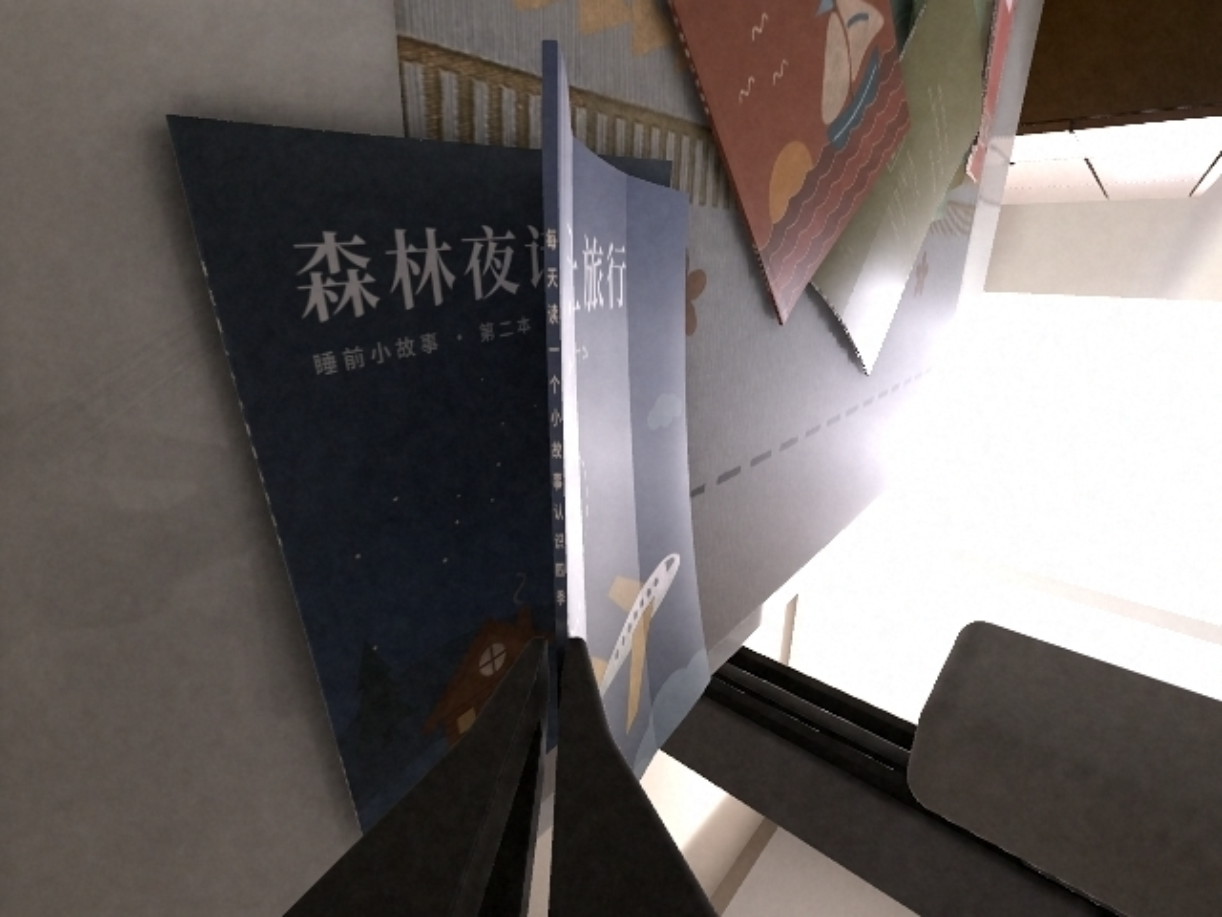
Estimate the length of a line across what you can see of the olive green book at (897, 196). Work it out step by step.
True size: about 22.9 cm
Edges: (844, 330), (974, 6)
Size in the image = sqrt((974 - 844)^2 + (330 - 6)^2) = 349 px
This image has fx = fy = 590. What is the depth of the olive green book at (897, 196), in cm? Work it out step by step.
Depth = focal length * true size / size in the image = 590 * 22.9 / 349 = 38.7 cm
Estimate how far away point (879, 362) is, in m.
0.51
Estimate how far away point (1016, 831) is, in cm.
39.6
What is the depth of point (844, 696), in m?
0.59
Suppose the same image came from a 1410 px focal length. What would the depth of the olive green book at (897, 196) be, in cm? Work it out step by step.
Depth = focal length * true size / size in the image = 1410 * 22.9 / 349 = 92.5 cm
